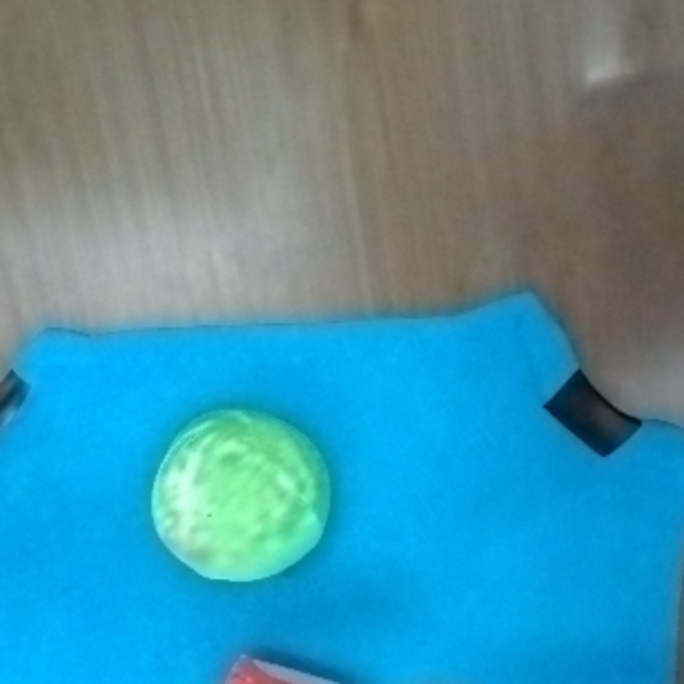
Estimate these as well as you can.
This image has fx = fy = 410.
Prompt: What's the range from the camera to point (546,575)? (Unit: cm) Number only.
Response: 12.9

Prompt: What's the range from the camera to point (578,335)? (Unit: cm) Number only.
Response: 13.8

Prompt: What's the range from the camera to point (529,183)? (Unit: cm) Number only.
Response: 14.7

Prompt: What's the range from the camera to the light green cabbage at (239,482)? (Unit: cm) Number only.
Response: 13.2

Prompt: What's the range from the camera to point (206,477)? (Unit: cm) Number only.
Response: 13.4

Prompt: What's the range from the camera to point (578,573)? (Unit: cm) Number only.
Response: 12.7

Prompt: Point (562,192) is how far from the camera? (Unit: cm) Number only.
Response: 14.4

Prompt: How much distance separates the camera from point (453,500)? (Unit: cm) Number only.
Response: 14.0

